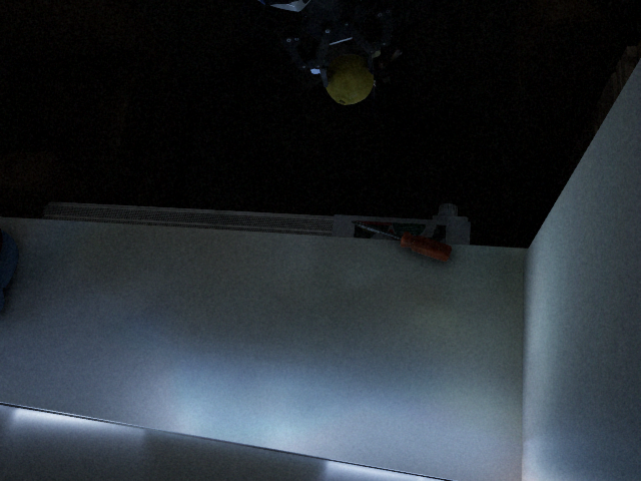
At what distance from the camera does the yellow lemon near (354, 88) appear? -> About 0.67 m.
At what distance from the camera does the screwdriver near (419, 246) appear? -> About 0.87 m.
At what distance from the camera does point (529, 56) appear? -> About 1.39 m.
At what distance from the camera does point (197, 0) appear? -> About 2.34 m.
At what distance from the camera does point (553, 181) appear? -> About 1.69 m.
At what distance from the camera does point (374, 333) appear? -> About 0.87 m.
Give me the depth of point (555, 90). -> About 1.31 m.
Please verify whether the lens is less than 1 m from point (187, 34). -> No.
